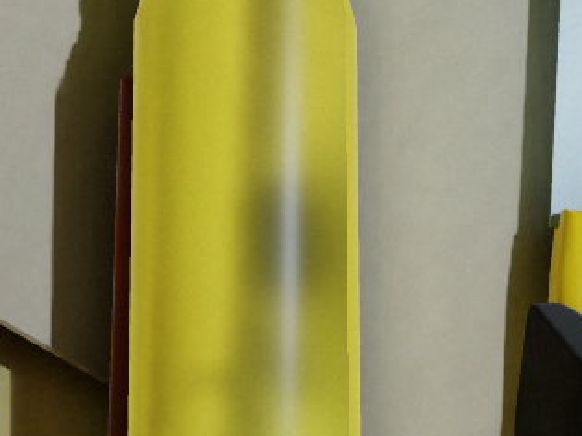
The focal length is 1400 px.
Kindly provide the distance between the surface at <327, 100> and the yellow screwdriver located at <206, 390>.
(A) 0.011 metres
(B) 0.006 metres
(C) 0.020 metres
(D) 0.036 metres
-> (D) 0.036 metres
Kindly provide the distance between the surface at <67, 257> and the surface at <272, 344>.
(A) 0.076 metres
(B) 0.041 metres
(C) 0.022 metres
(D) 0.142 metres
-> (B) 0.041 metres
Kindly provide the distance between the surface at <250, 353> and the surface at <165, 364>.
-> 0.010 metres.
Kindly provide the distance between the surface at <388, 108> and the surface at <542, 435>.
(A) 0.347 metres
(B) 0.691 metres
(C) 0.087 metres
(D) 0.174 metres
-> (C) 0.087 metres
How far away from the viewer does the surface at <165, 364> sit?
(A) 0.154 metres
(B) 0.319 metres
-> (A) 0.154 metres
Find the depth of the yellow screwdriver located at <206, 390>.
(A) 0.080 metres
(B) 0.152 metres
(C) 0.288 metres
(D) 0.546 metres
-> (B) 0.152 metres
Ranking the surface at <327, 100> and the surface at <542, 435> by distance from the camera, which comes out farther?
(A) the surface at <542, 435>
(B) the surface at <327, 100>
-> (B) the surface at <327, 100>
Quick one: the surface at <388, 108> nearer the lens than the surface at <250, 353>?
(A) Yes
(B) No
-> (B) No
